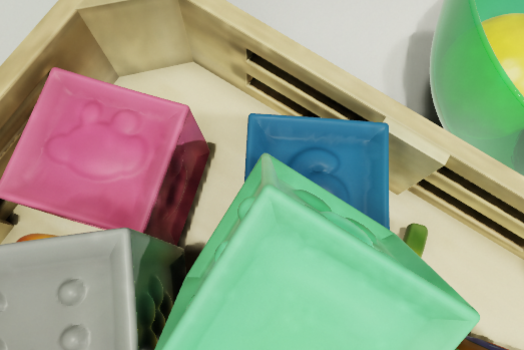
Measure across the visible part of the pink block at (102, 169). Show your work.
Real size: about 5.3 cm
Edges: (87, 224), (126, 88)
Apparent size = sqrt((126 - 87)^2 + (224 - 88)^2) = 141 px
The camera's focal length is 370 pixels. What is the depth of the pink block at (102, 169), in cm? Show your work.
Distance from the camera = focal length * real size / apparent size = 370 * 5.3 / 141 = 13.9 cm
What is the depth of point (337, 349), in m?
0.08
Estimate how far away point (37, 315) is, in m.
0.09
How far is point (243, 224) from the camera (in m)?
0.07
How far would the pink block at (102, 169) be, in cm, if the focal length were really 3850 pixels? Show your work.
Distance from the camera = focal length * real size / apparent size = 3850 * 5.3 / 141 = 144.7 cm
